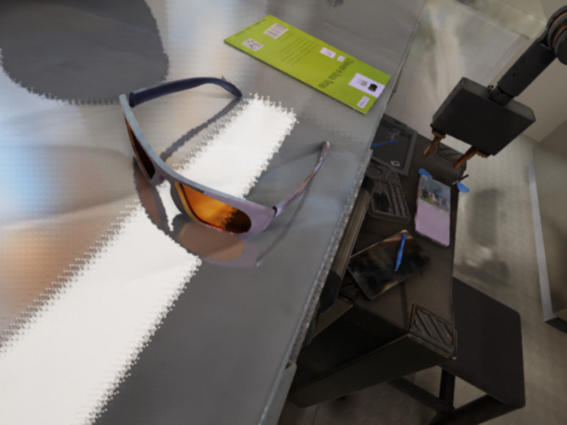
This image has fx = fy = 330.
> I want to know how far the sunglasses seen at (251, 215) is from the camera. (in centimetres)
21.5
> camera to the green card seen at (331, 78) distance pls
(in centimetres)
39.8
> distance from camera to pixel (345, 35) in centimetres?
48.8
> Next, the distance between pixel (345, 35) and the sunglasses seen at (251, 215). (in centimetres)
39.8
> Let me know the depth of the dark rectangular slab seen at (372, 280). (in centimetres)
52.5
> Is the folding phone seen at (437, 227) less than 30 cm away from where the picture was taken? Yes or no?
No
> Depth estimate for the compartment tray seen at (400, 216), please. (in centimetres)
62.5
